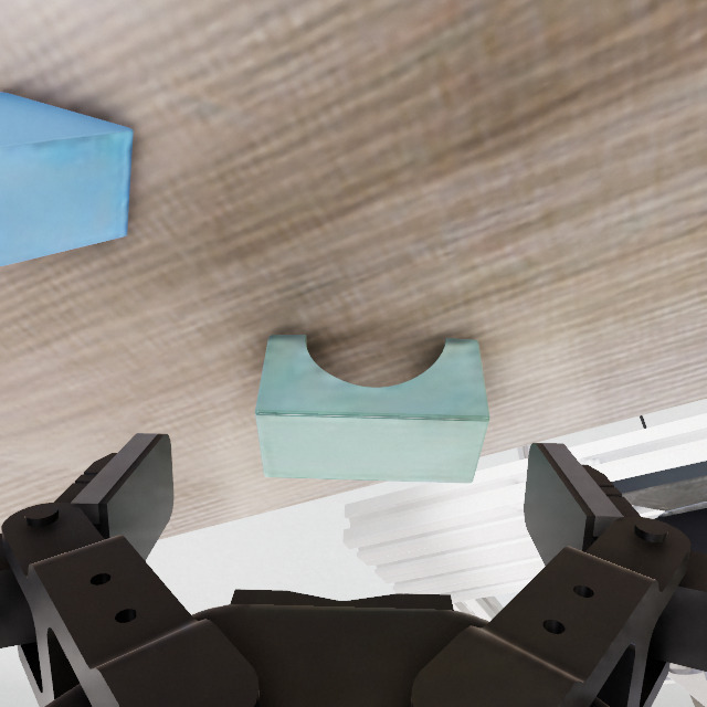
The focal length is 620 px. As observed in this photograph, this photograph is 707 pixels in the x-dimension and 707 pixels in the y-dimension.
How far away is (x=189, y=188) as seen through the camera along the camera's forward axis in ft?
0.482

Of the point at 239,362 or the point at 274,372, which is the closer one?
the point at 274,372

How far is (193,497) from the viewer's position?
24.3 centimetres

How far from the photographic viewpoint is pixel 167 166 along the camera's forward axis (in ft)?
0.469

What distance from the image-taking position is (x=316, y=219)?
15.2cm

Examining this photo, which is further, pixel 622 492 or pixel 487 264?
pixel 622 492

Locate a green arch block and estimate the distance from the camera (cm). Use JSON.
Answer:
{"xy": [398, 418], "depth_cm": 15.7}

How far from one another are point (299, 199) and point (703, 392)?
13.7 cm

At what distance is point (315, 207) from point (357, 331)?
0.138ft

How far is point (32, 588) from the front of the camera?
0.275ft

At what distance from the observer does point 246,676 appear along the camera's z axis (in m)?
0.060

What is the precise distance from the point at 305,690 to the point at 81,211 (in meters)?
0.115

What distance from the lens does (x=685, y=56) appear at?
0.401ft

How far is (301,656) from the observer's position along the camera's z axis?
75 mm

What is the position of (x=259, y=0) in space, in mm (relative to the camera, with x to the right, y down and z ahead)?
(-18, -68, 118)

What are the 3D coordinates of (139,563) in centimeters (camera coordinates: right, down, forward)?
(-2.9, 2.8, 8.2)

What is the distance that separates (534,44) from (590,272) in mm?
61

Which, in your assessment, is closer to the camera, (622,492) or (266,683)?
(266,683)
